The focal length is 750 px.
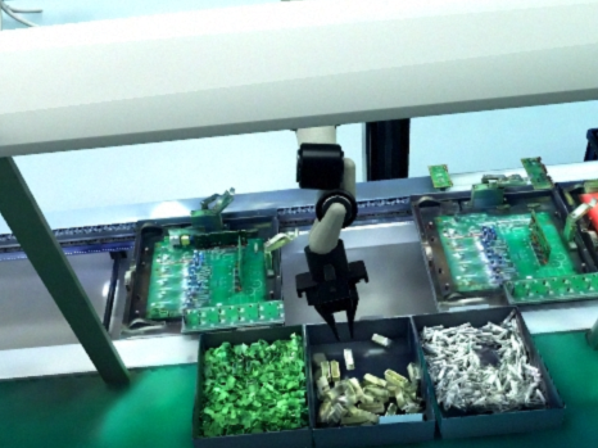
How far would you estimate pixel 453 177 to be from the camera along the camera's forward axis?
146.8 centimetres

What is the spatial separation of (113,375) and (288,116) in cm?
62.4

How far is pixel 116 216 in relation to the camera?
57.32 inches

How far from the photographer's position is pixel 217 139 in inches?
111.91

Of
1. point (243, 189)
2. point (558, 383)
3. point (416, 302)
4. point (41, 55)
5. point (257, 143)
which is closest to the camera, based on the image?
point (41, 55)

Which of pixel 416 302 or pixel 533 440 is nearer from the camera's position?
pixel 533 440

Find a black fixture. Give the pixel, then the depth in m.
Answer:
[256,225], 1.427 m

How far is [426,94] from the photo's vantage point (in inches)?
27.51

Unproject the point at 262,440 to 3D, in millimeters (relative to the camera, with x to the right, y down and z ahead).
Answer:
(-49, 288, 996)

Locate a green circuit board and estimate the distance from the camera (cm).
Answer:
[542, 180], 144.1 cm

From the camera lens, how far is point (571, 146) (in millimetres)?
2648

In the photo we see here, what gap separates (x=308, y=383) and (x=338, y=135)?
6.022 feet

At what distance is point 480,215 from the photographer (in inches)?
55.16

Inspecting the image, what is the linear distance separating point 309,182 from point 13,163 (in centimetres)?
40.0

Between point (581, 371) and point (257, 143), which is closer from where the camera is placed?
point (581, 371)

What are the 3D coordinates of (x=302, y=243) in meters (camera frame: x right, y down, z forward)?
(0.006, 0.039, 1.530)

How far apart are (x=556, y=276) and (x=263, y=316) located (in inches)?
18.90

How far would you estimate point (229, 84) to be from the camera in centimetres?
73.9

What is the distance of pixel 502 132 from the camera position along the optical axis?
2739 mm
